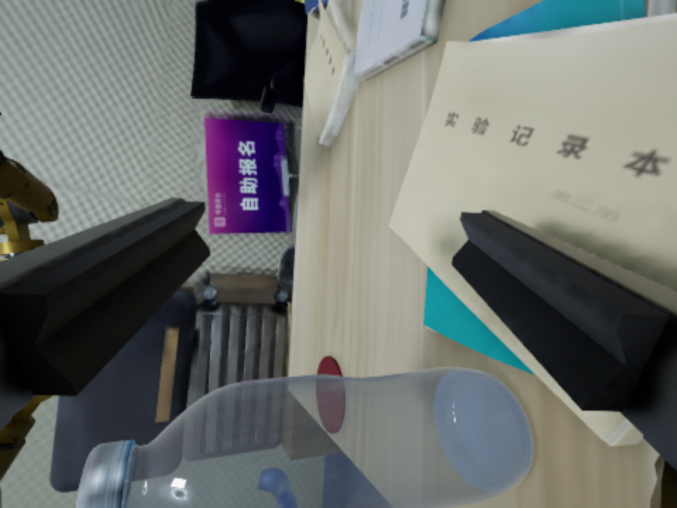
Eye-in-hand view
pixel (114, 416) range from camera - 105.4 cm
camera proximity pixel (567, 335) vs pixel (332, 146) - Pixel (567, 335)
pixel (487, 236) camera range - 9.5 cm
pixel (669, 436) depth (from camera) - 5.1 cm
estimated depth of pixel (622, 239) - 11.9 cm
